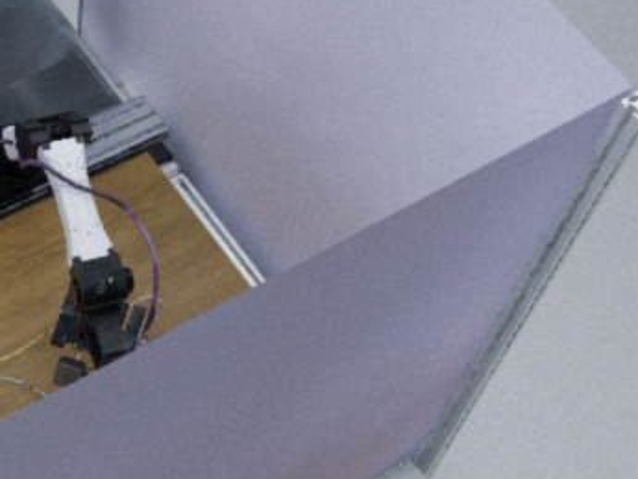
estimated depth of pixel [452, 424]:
2.1 m
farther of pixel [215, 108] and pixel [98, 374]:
Pixel [215, 108]
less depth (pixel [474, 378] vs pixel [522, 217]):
Pixel [522, 217]
